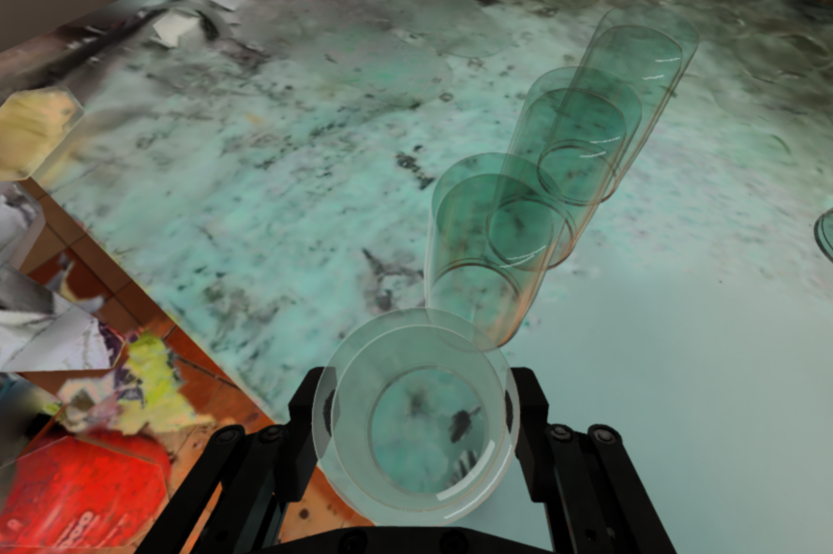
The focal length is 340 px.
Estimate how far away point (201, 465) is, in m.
0.07
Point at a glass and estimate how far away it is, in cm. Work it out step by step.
Position in the image: (387, 449)
Opposite edges: (312, 416), (519, 416)
Size in the image = 519 − 312 = 207 px
True size ≈ 5.0 cm
Depth = focal length × true size ÷ size in the image = 340 × 5.0 ÷ 207 = 8.2 cm
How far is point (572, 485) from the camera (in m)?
0.07
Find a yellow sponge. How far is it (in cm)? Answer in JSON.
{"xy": [13, 142], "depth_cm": 26.5}
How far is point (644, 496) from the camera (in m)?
0.07
